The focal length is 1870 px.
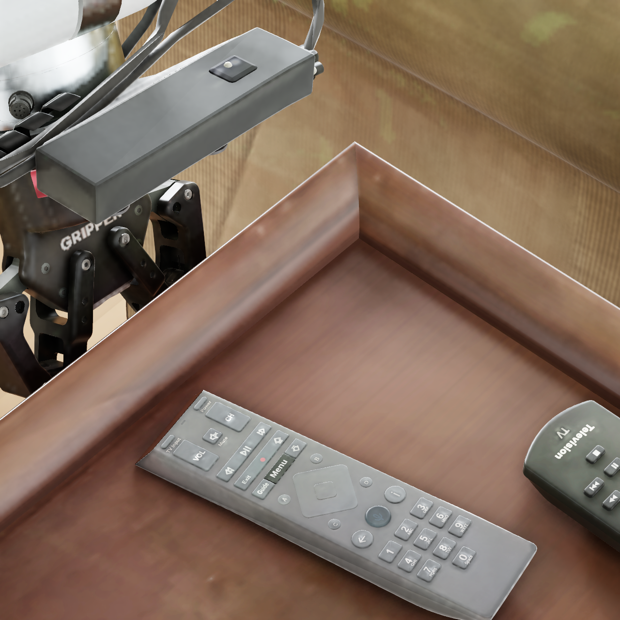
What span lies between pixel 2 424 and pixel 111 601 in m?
0.093

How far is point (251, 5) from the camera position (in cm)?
129.0

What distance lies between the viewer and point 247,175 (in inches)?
55.72

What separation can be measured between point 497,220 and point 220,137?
0.467 meters

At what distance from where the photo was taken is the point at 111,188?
0.775 m

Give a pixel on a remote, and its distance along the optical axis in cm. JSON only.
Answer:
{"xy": [215, 467], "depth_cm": 82.3}

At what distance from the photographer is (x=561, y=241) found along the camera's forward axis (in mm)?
1228

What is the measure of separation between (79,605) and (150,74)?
69.4 cm

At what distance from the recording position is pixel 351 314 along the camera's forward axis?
0.903m

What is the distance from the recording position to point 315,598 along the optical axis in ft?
2.621

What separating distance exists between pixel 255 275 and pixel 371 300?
6.0 cm

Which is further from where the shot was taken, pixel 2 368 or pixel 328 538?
pixel 2 368

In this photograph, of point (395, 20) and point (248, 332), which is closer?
point (248, 332)

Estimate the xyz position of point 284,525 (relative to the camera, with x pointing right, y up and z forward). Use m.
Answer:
(-0.011, -0.093, 0.804)

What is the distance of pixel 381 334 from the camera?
35.25 inches

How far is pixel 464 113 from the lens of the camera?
3.975 feet

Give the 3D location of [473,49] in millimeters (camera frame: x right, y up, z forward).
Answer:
(95, 152, 1090)

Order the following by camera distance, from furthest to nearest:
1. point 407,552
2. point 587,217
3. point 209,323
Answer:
point 587,217 > point 209,323 > point 407,552
